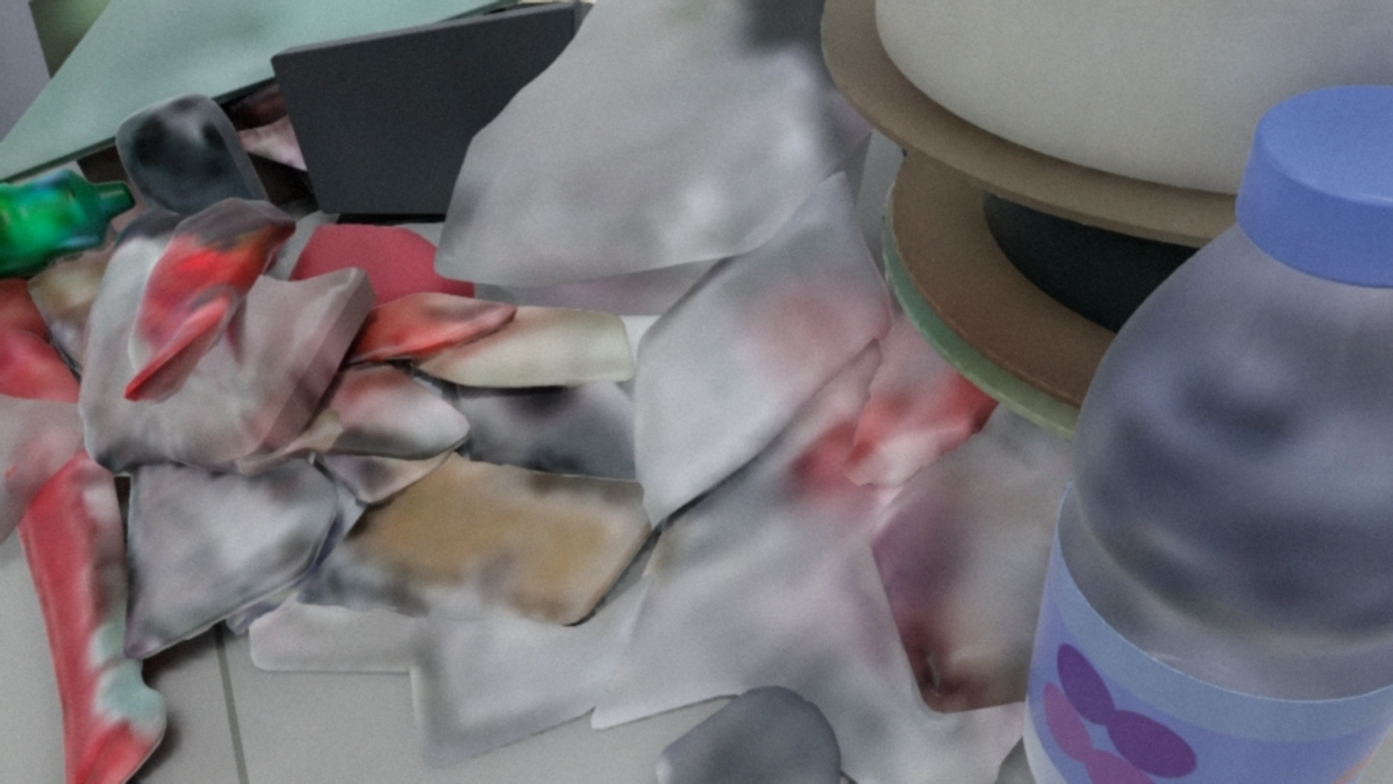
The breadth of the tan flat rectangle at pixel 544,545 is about 5 cm.
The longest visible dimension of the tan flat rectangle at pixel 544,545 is 8 cm.
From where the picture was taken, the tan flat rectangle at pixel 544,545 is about 30 cm away.
